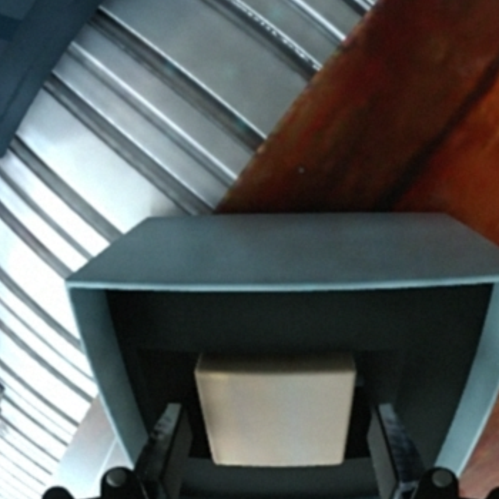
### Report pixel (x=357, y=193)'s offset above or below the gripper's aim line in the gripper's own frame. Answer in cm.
up 7.6

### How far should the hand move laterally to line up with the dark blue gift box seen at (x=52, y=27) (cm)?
left 9.9

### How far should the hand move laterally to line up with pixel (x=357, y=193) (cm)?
right 3.5

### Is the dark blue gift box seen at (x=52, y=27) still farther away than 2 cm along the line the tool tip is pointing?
Yep

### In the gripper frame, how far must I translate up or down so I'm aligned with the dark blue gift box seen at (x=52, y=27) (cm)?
up 15.8

